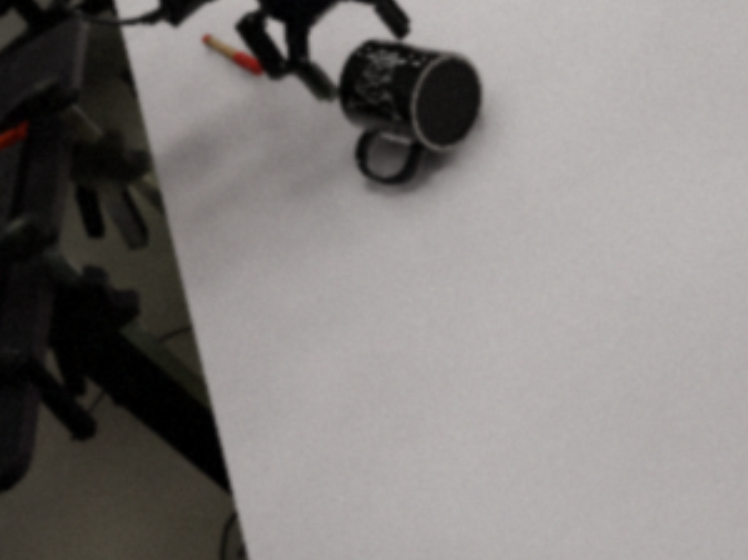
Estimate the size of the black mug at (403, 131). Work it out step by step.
Actual span ≈ 12.0 cm
Opposite edges: (393, 187), (419, 45)
Span in pixels = √((419 - 393)² + (187 - 45)²) = 144 px
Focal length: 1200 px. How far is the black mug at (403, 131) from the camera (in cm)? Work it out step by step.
Depth = focal length · actual span / span in pixels = 1200 · 12.0 / 144 = 100.0 cm
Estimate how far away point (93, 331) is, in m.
1.044
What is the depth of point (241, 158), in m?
1.179
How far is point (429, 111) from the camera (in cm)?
98.9
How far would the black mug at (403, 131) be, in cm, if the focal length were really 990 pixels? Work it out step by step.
Depth = focal length · actual span / span in pixels = 990 · 12.0 / 144 = 82.5 cm
